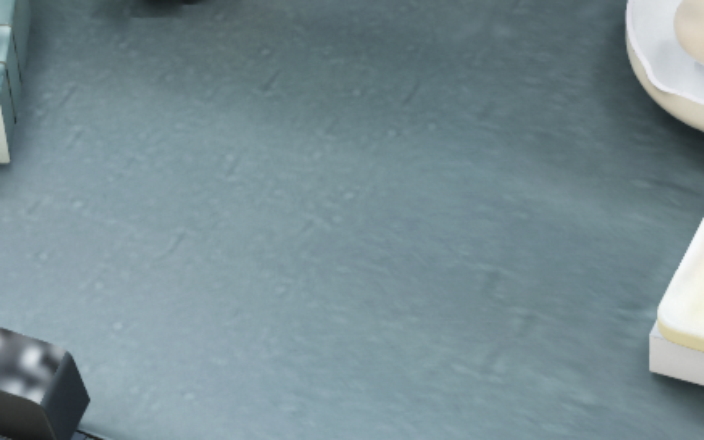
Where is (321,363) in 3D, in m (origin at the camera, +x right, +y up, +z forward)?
(-0.012, -0.056, 1.346)

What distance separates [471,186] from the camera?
55.55 inches

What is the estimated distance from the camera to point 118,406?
4.383ft

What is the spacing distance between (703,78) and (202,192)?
21.7 centimetres

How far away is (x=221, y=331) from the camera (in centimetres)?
136.1

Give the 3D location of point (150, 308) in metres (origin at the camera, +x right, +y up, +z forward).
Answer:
(-0.081, -0.036, 1.372)

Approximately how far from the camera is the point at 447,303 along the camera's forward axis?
1365mm

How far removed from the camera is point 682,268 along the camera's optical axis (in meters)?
1.327

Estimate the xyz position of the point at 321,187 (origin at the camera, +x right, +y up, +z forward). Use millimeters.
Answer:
(-13, 13, 1415)

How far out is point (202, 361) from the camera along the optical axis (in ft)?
4.430

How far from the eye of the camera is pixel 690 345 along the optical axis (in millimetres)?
1308

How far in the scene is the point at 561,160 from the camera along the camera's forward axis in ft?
4.655

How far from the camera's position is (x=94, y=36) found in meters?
1.487
